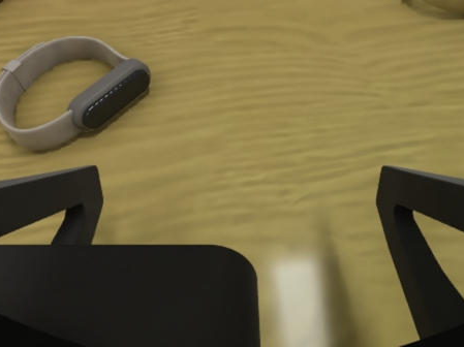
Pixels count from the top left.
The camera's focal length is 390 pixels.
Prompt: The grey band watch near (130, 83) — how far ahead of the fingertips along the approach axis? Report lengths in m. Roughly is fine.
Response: 0.09 m

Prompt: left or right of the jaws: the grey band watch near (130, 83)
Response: left

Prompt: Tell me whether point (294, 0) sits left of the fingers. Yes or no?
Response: no

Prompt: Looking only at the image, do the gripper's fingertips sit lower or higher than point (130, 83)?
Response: lower

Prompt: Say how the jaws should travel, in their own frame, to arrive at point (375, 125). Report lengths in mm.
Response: right: 71 mm, down: 11 mm and forward: 82 mm

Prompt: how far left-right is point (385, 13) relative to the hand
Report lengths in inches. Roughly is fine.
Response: right: 4 in

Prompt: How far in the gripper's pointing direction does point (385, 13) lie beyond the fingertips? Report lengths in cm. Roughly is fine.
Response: 16 cm

